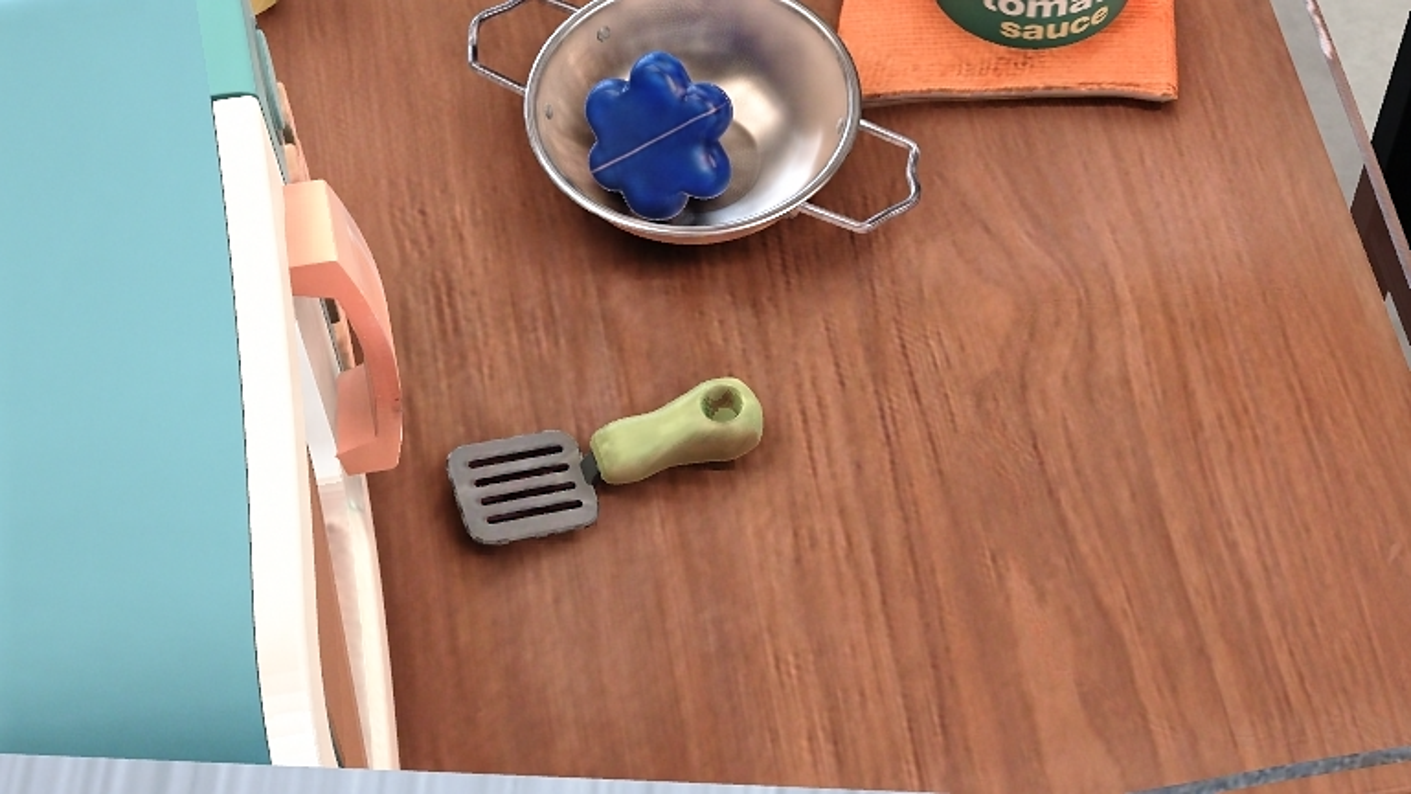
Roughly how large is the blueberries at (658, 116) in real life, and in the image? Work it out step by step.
Real size ≈ 4.9 cm
Edge pixels: (658, 51), (658, 220)
Size in the image = 220 - 51 = 169 px
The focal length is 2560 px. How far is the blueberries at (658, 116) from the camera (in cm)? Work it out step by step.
Depth = focal length × real size / size in the image = 2560 × 4.9 / 169 = 74.2 cm
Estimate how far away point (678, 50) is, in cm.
78.2
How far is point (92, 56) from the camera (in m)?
0.60
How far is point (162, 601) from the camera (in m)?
0.52
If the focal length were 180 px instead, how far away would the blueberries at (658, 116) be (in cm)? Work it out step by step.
Depth = focal length × real size / size in the image = 180 × 4.9 / 169 = 5.2 cm
